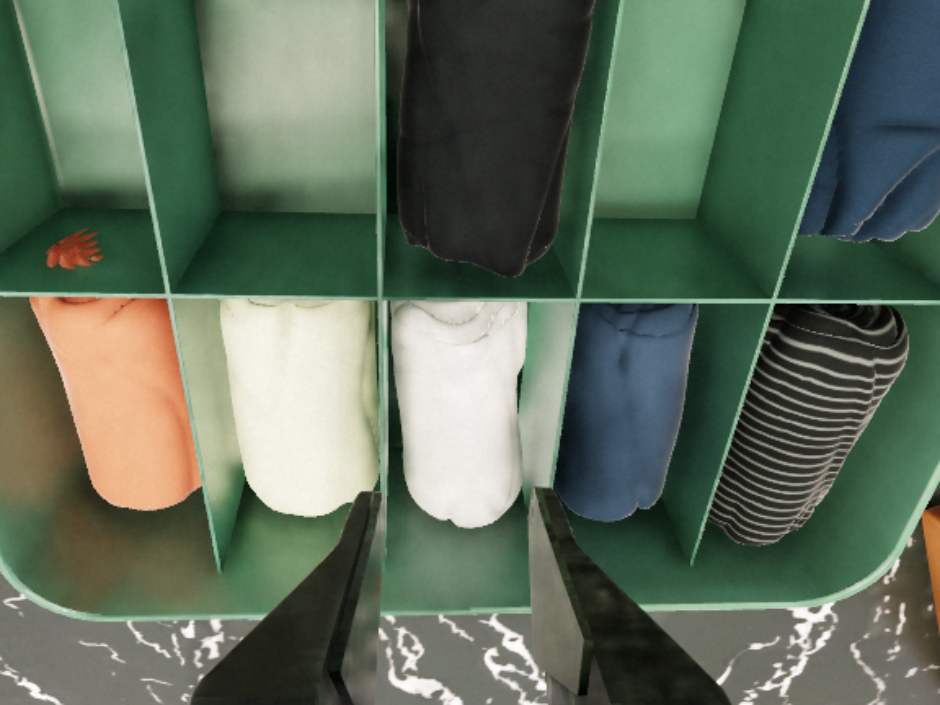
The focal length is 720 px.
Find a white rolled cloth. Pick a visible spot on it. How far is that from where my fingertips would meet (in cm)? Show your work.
Where the fingertips would meet: at (452, 542), depth ~ 19.2 cm
White rolled cloth: at (443, 446), depth ~ 25.5 cm
Forward = object depth - fingertip depth = 25.5 - 19.2 = 6.3 cm
Right of the fingertips ~ -0.3 cm
Down from the fingertips ~ -1.7 cm
Distance = sqrt(forward**2 + right**2 + down**2) = sqrt(6.3**2 + (-0.3)**2 + (-1.7)**2) = 6.5 cm
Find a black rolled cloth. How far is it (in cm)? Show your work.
Position in the image: (490, 159)
Edges: (399, 125), (569, 140)
Span in the image = sqrt((569 - 399)**2 + (140 - 125)**2) = 171 px
Physical span ~ 4.8 cm
Depth = focal length * physical span / span in the image = 720 * 4.8 / 171 = 20.2 cm
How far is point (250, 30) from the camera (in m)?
0.23
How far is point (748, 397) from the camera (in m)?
0.25
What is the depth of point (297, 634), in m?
0.13
